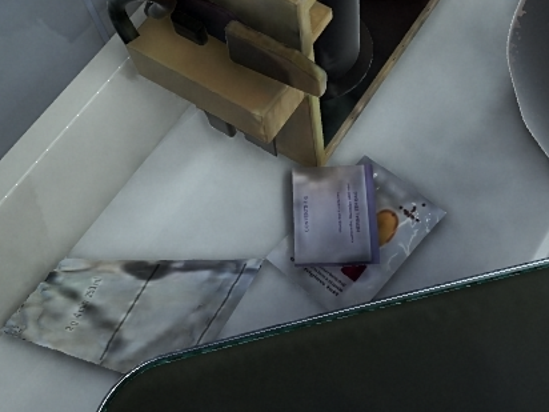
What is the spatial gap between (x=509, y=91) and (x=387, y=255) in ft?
0.56

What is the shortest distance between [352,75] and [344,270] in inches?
5.70

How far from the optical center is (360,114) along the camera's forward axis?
0.60m

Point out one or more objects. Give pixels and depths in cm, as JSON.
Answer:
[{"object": "foil wrapper", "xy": [111, 310], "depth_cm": 54.6}, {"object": "brown wooden slab", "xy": [309, 82], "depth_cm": 41.1}, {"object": "packets", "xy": [413, 224], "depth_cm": 54.9}]

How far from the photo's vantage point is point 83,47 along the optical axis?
0.50 m

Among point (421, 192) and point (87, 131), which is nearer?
point (87, 131)

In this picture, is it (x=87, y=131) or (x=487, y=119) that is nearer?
(x=87, y=131)

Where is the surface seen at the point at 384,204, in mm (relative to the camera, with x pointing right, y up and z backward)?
(80, 1, -558)

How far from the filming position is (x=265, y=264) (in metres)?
0.56

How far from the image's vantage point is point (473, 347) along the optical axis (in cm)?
30.0

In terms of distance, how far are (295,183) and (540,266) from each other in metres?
0.27

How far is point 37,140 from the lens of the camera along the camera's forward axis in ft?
1.63

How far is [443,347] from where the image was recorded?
0.988 feet

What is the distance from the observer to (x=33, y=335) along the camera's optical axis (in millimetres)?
540

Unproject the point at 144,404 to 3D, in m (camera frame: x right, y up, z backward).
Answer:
(-0.050, -0.077, -0.306)

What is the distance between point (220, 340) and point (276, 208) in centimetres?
26.3

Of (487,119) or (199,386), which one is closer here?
(199,386)

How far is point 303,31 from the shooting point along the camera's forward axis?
42.3 cm
